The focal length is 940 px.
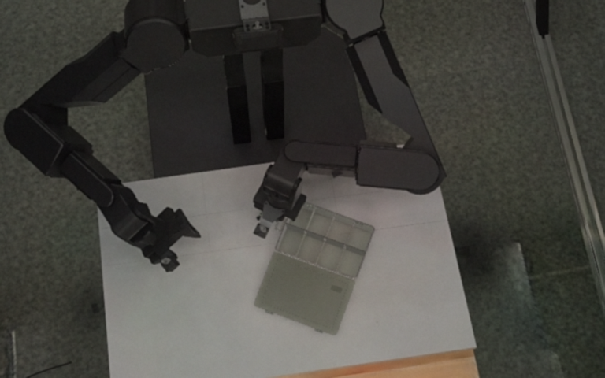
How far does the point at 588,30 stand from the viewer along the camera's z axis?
309.4 centimetres

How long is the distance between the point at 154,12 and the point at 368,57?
1.419ft

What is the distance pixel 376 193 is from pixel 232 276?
0.389 m

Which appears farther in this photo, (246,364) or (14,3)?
(14,3)

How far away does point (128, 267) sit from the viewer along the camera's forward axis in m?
2.144

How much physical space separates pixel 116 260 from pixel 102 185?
0.298 m

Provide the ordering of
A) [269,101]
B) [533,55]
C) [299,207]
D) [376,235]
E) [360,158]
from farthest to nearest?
[533,55], [269,101], [376,235], [299,207], [360,158]

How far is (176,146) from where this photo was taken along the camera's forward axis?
8.728 ft

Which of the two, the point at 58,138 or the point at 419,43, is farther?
the point at 419,43

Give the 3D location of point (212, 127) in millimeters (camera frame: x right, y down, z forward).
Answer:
(-256, -176, 2683)

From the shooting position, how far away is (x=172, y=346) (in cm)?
208.0

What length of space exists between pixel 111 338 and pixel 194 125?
2.608 feet

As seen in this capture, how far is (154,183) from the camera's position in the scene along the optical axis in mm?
2218

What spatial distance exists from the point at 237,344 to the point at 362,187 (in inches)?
18.48

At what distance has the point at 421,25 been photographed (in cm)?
309.0

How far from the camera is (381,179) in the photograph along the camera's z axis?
1915 millimetres

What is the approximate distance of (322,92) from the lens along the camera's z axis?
8.950ft

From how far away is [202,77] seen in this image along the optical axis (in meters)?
2.739

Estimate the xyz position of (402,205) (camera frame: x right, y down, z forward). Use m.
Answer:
(0.233, 0.040, 2.208)

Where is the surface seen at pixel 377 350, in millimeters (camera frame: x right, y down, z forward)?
(166, 356, 2085)

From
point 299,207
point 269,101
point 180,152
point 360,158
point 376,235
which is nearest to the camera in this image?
point 360,158

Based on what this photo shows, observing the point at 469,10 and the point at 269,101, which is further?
the point at 469,10

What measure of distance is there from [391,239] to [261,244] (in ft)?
0.983
